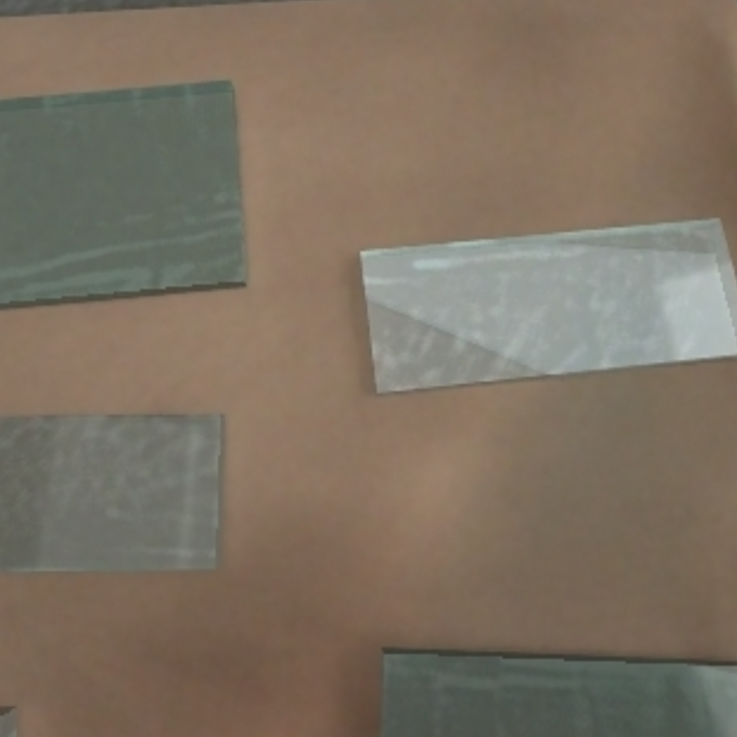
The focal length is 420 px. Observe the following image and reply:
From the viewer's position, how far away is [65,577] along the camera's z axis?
70 mm

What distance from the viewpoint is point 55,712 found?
64 mm

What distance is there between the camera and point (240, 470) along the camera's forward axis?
0.076 metres

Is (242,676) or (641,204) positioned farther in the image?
(641,204)

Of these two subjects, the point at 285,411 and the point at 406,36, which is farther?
the point at 406,36

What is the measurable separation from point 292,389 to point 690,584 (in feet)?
0.264

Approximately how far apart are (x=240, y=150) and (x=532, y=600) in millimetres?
105

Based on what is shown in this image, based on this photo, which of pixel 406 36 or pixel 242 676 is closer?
pixel 242 676

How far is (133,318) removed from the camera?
0.082 metres

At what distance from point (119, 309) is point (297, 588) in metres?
0.064

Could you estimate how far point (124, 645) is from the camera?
6.7 centimetres

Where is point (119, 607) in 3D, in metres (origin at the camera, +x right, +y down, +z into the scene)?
(-0.045, 0.043, 0.069)

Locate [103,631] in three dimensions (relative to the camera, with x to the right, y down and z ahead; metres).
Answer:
(-0.047, 0.047, 0.068)

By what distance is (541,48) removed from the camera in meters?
0.102

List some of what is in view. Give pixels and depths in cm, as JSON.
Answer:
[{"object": "glass pane", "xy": [95, 226], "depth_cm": 8.4}]

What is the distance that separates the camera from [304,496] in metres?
0.075

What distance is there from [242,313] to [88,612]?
0.061 m

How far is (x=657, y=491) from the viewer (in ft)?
0.259
